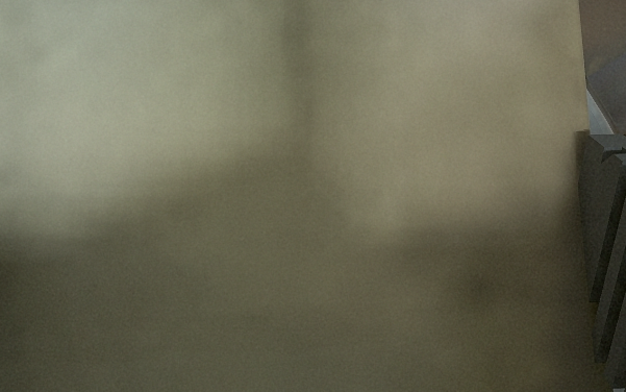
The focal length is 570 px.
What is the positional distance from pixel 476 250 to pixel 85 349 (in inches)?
1.87

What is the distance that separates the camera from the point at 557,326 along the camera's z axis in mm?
68

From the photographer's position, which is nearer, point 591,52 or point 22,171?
point 22,171

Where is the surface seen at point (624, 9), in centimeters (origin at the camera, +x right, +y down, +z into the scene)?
(7.9, -4.7, 14.5)

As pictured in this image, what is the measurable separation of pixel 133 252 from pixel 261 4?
0.114ft

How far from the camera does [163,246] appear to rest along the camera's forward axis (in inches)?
2.70

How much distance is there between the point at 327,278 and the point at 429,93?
0.086 feet

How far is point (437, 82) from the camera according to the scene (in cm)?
7.2

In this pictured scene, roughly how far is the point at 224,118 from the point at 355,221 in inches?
0.81

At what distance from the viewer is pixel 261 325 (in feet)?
0.221

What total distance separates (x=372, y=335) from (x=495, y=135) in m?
0.029

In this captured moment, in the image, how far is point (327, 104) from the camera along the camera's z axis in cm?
7.1

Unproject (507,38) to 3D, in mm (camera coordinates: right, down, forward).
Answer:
(25, -20, 73)

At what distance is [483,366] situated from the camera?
0.067 m

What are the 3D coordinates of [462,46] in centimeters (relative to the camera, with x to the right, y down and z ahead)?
(1.9, -1.9, 7.2)

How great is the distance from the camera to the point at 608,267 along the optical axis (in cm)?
6.3

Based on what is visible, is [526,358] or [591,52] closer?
[526,358]

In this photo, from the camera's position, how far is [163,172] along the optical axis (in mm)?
70

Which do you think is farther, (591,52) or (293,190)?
(591,52)

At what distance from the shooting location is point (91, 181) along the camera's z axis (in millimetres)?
70

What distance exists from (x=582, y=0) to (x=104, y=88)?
125mm
